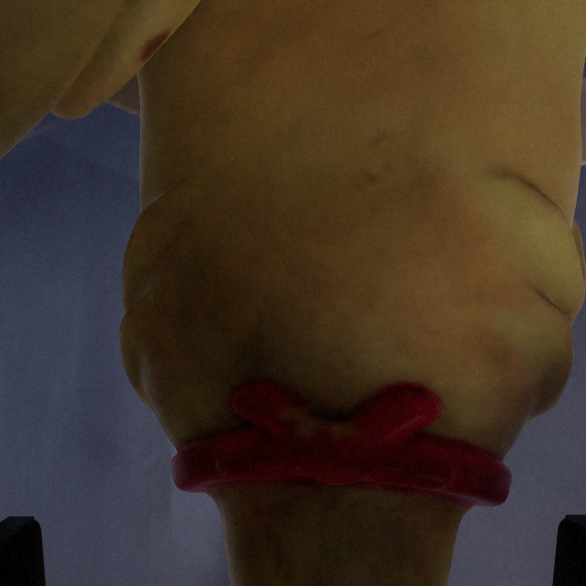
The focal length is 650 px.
1. Depth estimate for the spot at (418,475), please. I need it in inches. Number only.
3.1
2. Tell me the distance between the spot at (264,213) and the spot at (502,498). I need it in inches. Number only.
2.0
3. Estimate the true distance between the spot at (270,567) and the spot at (446,168). I need it in inches. Number only.
2.3
4. The spot at (270,567) is how far from the camera, in inches? Number only.
3.2
5. what's the real distance the spot at (418,475) to the spot at (160,9)
I need it in inches. Number only.
2.5
